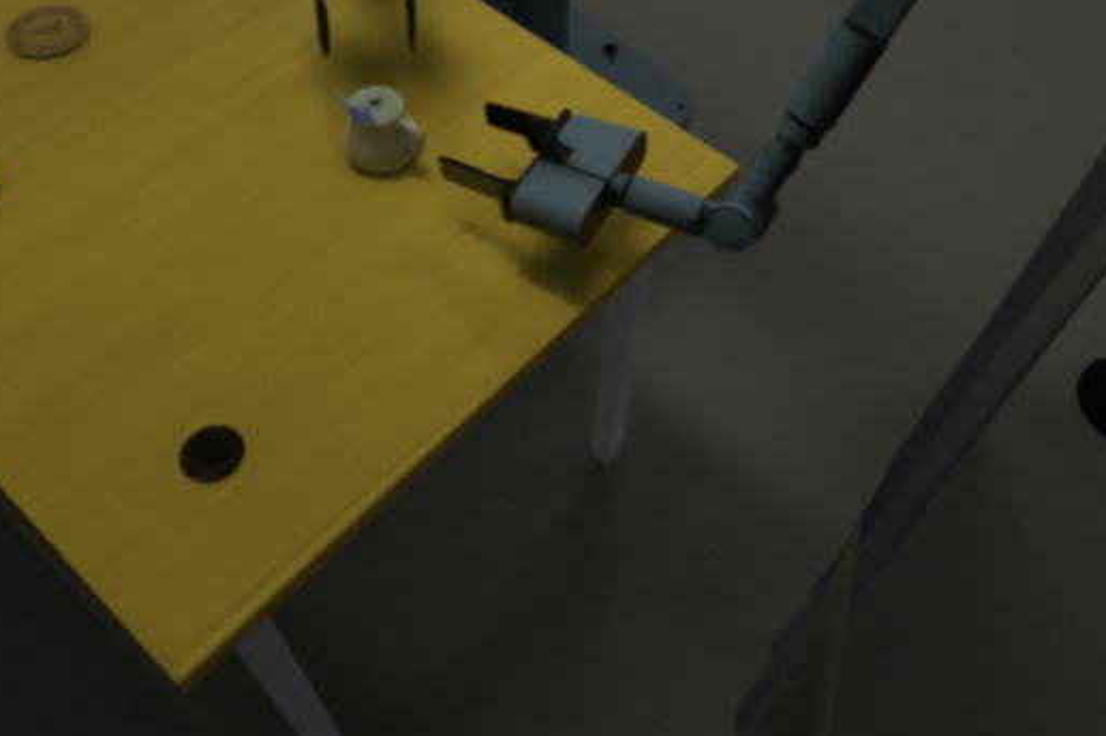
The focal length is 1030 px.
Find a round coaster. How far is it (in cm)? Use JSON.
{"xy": [73, 28], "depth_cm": 130.6}
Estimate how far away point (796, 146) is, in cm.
100.8
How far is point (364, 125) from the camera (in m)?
1.15
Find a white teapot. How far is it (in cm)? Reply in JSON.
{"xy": [394, 152], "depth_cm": 117.8}
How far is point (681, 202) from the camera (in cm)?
103.9
